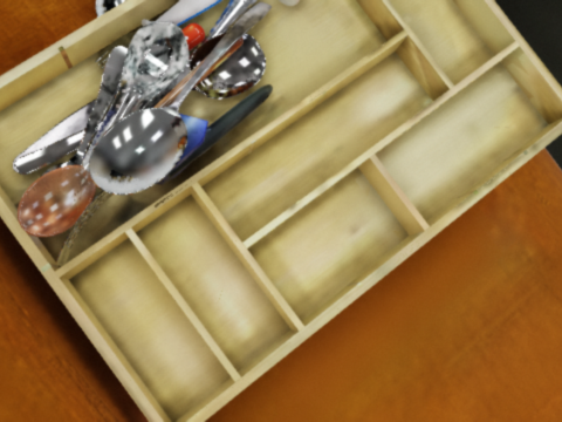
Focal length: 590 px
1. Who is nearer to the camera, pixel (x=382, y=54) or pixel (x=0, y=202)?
Pixel (x=0, y=202)
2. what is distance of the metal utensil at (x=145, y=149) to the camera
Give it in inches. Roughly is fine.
Roughly 17 inches
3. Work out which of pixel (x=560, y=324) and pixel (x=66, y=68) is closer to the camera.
Pixel (x=66, y=68)
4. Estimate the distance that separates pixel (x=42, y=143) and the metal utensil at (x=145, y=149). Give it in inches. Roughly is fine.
Roughly 4 inches
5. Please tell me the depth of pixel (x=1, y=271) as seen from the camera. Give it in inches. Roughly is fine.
Roughly 18 inches
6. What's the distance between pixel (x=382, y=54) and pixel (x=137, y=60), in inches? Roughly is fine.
Roughly 8 inches
